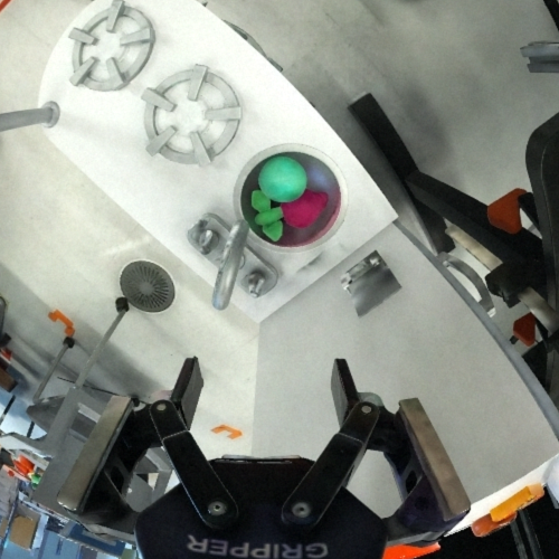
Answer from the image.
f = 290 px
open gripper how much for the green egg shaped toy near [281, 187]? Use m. 0.065
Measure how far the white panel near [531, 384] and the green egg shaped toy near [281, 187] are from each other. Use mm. 343
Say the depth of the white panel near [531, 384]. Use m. 0.145
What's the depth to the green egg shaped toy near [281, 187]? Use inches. 14.4
